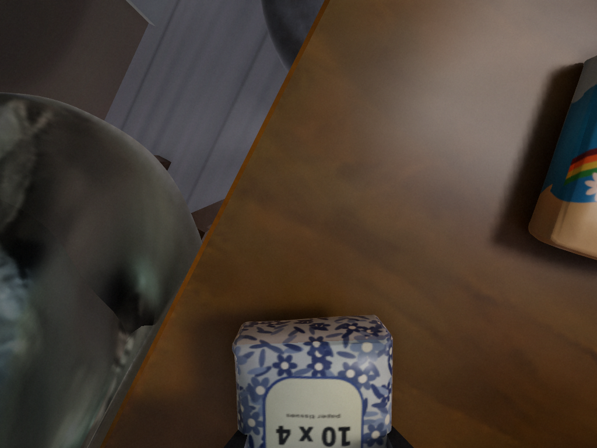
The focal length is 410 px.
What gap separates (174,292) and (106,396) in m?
0.052

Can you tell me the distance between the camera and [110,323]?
0.186 m

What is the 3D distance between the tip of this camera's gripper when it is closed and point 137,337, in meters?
0.087

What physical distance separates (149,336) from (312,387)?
4.12 inches

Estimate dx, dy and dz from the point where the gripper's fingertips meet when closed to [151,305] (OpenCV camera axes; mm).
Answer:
(-72, -30, 45)

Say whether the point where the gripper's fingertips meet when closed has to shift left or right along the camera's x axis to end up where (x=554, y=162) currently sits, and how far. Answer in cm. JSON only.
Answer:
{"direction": "right", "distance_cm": 9.0}

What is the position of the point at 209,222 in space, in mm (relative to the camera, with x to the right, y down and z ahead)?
(-117, -2, 537)

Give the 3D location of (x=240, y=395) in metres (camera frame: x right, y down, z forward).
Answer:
(-0.017, 0.051, 0.122)

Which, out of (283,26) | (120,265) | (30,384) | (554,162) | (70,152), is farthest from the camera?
(283,26)

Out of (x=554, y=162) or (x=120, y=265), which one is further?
(x=120, y=265)

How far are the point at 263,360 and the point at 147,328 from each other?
8.5 cm

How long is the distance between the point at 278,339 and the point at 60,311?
8.20 inches

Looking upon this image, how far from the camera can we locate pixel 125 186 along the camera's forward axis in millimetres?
235

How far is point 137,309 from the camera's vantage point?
0.595ft

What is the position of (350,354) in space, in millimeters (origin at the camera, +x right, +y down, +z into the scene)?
(15, 38, 120)

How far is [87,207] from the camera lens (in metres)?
0.262

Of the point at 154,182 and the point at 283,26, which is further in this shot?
the point at 283,26

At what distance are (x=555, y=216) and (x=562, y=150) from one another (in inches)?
1.01

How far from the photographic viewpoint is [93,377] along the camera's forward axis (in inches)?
7.65

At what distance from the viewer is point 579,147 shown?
0.455ft

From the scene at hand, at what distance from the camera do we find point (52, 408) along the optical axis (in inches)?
8.71

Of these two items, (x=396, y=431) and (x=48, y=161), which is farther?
(x=48, y=161)

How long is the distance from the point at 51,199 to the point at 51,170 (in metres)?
0.021

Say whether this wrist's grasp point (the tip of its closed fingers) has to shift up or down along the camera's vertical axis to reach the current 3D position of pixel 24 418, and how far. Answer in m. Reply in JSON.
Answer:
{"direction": "down", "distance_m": 0.052}

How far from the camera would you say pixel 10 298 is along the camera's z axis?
0.334 m

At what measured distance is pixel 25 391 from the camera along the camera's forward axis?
0.879 ft

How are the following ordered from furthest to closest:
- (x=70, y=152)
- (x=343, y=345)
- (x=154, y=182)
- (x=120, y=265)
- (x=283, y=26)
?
(x=283, y=26) > (x=70, y=152) > (x=154, y=182) > (x=120, y=265) > (x=343, y=345)
